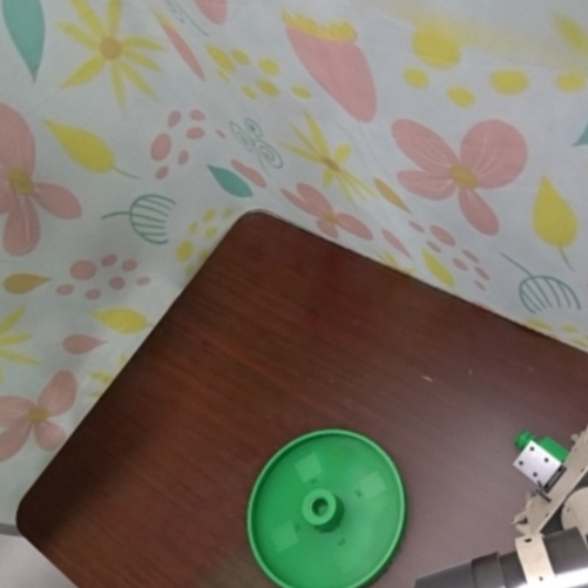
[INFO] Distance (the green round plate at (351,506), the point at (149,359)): 41 centimeters
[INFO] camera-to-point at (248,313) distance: 88 centimeters
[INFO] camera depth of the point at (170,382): 87 centimeters
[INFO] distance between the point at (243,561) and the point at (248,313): 37 centimeters
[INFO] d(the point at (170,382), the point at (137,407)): 6 centimeters
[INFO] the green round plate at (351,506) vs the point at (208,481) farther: the point at (208,481)
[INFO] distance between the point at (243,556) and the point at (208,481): 12 centimeters
